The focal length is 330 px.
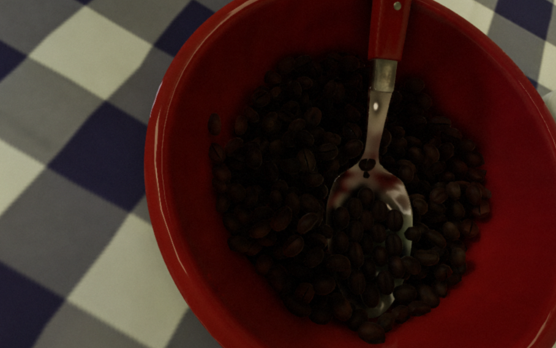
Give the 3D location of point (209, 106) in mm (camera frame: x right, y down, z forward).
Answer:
(-28, -28, 133)

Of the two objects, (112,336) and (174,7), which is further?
(174,7)

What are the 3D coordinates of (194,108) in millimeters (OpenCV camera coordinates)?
(-32, -25, 122)

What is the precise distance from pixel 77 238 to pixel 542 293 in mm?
181

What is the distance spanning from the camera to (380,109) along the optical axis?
0.468 feet

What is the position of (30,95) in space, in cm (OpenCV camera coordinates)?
(-11.8, -3.7, 15.3)

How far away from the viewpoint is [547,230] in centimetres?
12.8

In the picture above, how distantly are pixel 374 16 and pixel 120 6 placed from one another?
0.447 ft

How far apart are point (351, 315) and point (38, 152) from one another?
154mm

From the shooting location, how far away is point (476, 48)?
0.473 feet

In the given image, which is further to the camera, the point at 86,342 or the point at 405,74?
the point at 405,74

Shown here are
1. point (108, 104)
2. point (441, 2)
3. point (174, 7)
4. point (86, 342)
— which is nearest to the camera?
point (86, 342)

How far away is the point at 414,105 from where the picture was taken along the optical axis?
166 millimetres

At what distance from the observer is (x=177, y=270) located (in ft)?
0.300

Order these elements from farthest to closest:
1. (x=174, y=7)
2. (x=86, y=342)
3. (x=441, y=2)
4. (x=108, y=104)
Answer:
(x=441, y=2) > (x=174, y=7) > (x=108, y=104) > (x=86, y=342)

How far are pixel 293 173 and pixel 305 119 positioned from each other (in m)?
0.026

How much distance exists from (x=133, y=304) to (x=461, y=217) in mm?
151

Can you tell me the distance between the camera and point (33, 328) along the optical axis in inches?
5.04

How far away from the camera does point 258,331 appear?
0.098 m

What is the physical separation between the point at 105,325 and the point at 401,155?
154 millimetres

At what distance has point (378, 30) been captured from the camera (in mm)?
133

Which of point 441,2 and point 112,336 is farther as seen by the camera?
point 441,2

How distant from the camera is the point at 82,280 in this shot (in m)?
0.136
